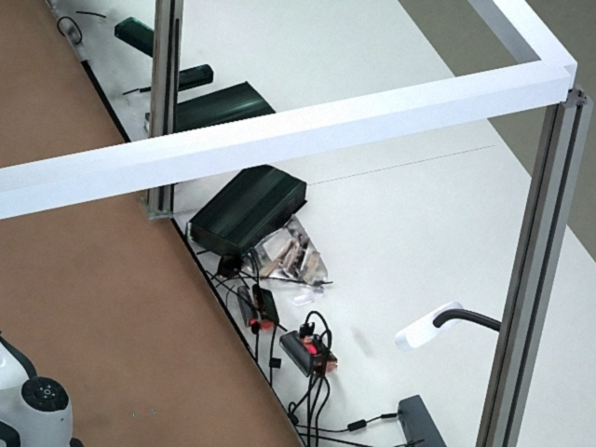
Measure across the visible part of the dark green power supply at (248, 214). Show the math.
True size ~ 12.9 cm
Endpoints: (222, 188), (268, 234)
Size in the image = sqrt((268 - 222)**2 + (234 - 188)**2) = 65 px
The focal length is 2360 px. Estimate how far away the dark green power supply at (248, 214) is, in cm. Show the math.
Depth = focal length * true size / size in the image = 2360 * 12.9 / 65 = 468.4 cm
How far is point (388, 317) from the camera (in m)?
4.315
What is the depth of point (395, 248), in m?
4.462
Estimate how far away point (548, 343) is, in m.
4.296
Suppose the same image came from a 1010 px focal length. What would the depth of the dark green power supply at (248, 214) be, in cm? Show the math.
Depth = focal length * true size / size in the image = 1010 * 12.9 / 65 = 200.4 cm
